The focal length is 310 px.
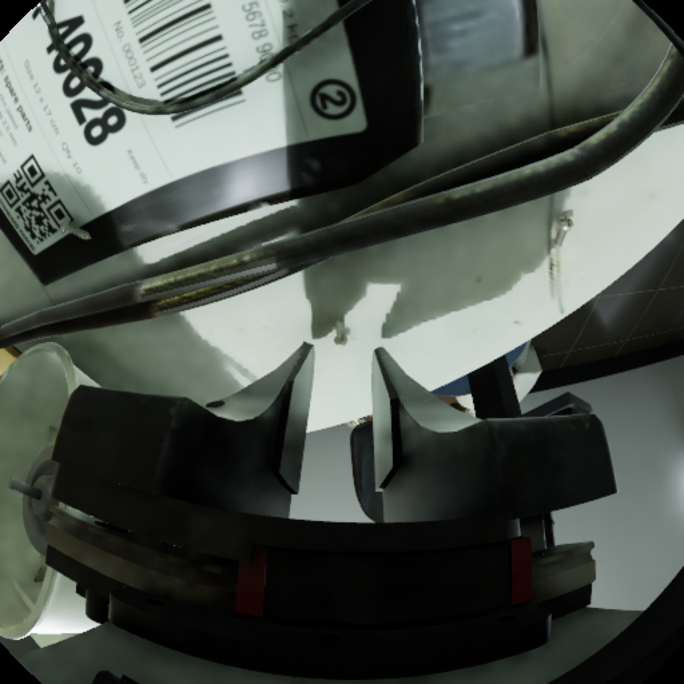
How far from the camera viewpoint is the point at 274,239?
106 millimetres

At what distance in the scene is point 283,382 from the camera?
0.313 ft

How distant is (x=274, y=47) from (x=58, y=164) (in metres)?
0.08

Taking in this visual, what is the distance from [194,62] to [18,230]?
0.376ft

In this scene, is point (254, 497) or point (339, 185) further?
point (339, 185)

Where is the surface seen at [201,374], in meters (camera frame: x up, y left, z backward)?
(-0.021, 0.090, -0.187)

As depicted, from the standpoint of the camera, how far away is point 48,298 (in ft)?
0.40

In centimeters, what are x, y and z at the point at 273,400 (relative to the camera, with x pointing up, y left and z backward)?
(-1.6, 1.9, -8.2)

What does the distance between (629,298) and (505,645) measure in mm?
1908

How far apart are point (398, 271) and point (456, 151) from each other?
0.171 ft

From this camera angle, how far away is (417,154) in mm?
79

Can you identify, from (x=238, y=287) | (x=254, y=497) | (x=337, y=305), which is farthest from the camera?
(x=337, y=305)

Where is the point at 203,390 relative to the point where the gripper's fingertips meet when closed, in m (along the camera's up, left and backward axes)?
(-0.034, 0.098, -0.064)

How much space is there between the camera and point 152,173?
7.6 cm

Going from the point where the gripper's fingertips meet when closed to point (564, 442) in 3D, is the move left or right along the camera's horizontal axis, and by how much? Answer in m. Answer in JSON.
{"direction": "right", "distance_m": 0.027}

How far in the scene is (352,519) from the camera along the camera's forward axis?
1.57 metres

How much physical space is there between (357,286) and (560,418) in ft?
0.33

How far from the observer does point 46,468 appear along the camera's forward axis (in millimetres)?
152

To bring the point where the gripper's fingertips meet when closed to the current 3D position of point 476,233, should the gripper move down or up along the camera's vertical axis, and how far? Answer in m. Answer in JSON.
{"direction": "up", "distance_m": 0.040}

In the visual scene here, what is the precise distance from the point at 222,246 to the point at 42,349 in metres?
0.18

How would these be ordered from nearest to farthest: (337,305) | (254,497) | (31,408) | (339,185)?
(254,497) < (339,185) < (337,305) < (31,408)

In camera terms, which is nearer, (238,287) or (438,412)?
(438,412)

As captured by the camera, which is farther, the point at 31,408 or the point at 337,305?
the point at 31,408

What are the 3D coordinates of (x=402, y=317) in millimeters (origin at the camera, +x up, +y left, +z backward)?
(11, -28, -141)

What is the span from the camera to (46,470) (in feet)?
0.49

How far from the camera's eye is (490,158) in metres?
0.07

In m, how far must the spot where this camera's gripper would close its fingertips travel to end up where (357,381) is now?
0.06
